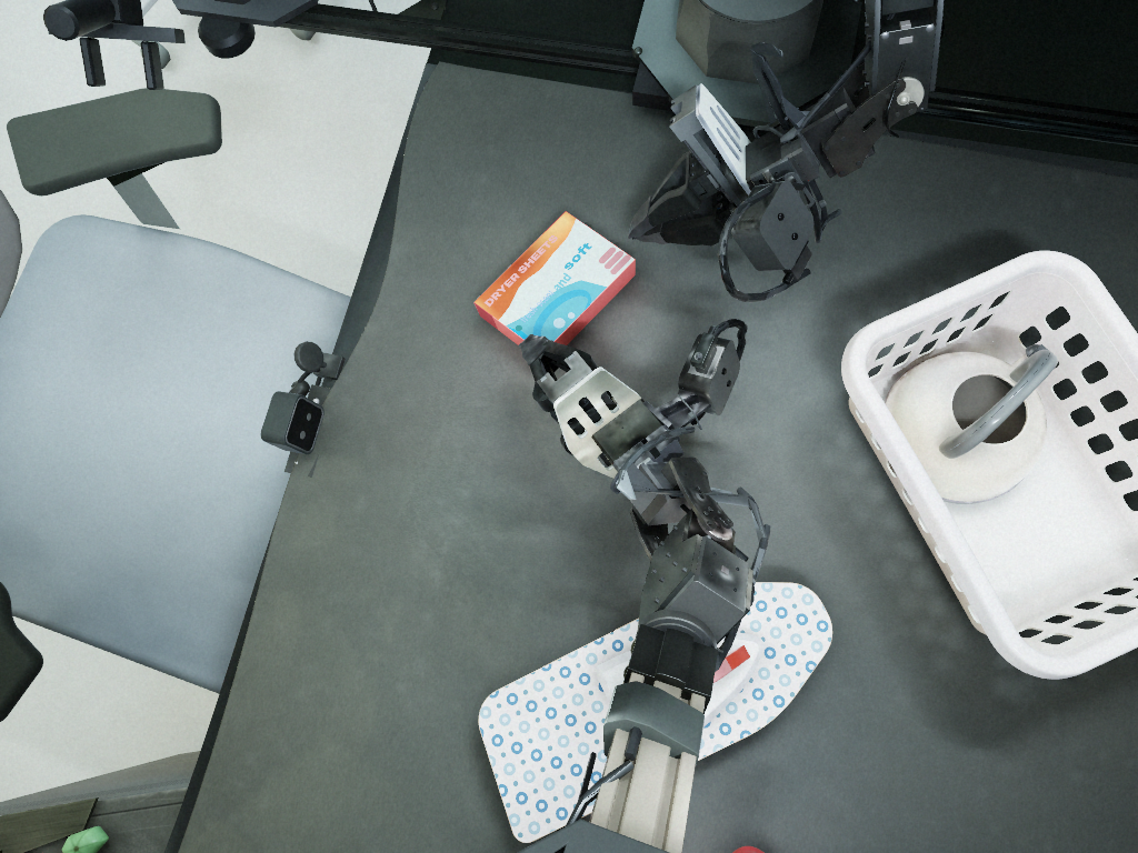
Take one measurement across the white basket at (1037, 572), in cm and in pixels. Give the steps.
True size ≈ 27.3 cm
Edges: (953, 286), (1127, 651)
Size in pixels = √((1127 − 953)² + (651 − 286)²) = 404 px
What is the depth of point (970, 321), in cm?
63.8
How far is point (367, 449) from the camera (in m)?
0.708
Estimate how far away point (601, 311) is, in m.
0.724
